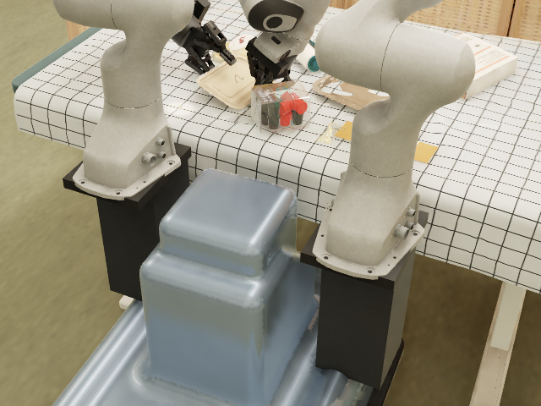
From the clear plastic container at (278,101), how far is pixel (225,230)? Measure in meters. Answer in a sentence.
As the crow flies, the clear plastic container at (278,101) to pixel (225,230) is 0.38 m.
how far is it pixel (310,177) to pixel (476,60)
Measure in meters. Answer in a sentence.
Between pixel (310,177) and pixel (476,60), the distance is 0.55 m.
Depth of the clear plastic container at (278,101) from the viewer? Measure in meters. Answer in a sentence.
From where the picture was taken, the clear plastic container at (278,101) is about 1.71 m away.
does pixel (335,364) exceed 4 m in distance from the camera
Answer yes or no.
no
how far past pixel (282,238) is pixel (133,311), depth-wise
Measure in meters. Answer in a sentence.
How much farther pixel (133,311) is than pixel (282,238) from the camera: 0.28 m.
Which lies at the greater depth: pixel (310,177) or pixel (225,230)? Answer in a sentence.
Of pixel (310,177) and pixel (225,230), the camera is farther from pixel (310,177).
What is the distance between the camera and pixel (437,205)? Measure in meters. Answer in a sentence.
Along the camera's viewing axis, pixel (437,205) is 1.61 m out.
